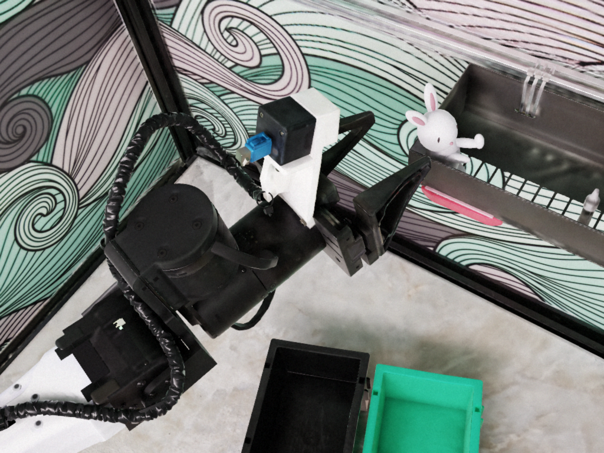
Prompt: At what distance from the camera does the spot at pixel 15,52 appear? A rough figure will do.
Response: about 83 cm

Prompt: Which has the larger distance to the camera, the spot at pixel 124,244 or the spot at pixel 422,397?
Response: the spot at pixel 422,397

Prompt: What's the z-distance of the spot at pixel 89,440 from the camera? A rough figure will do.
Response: about 48 cm

